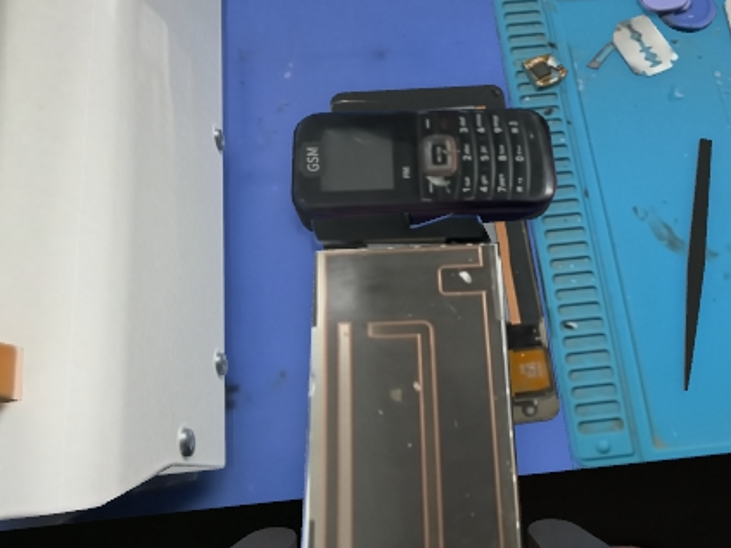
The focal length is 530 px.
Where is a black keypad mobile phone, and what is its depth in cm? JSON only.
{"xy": [458, 178], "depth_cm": 22.2}
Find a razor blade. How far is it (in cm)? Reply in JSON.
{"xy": [629, 35], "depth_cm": 25.9}
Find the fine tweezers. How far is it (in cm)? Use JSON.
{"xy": [697, 275], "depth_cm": 22.6}
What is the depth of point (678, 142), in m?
0.246
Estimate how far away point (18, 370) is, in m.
0.111
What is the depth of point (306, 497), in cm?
19.3
